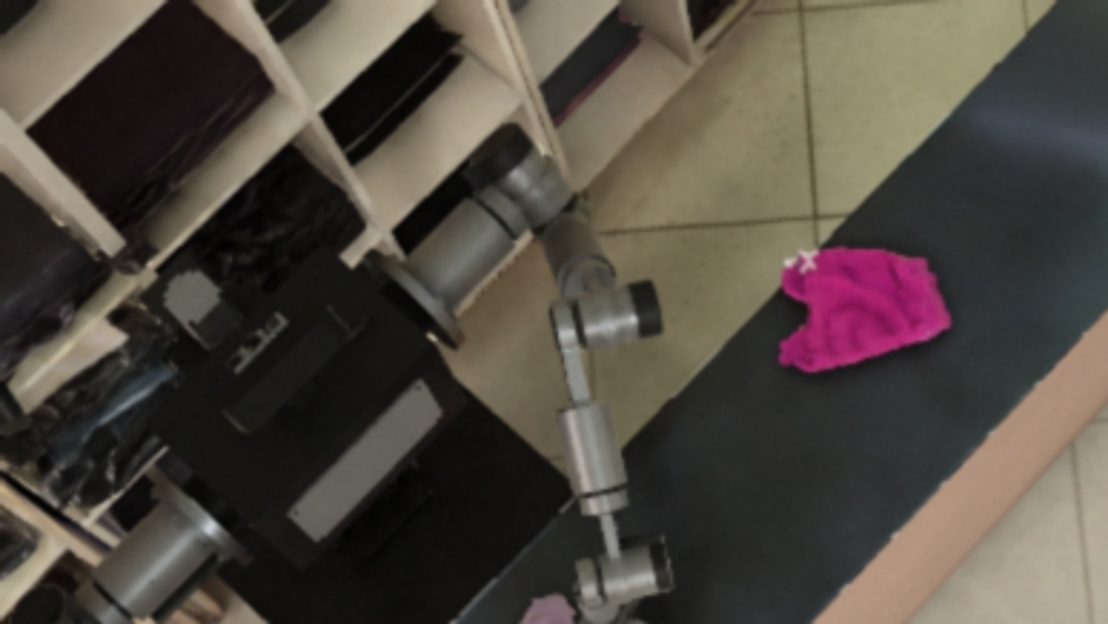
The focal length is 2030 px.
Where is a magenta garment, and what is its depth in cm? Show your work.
Position in the image: (851, 316)
Edge pixels: (810, 310), (947, 310)
Apparent span = 947 − 810 = 137 px
Actual span ≈ 17.5 cm
Depth = focal length × actual span ÷ apparent span = 2030 × 17.5 ÷ 137 = 259.3 cm
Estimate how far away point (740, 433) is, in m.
2.593
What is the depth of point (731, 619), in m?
2.528
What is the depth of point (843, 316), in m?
2.611
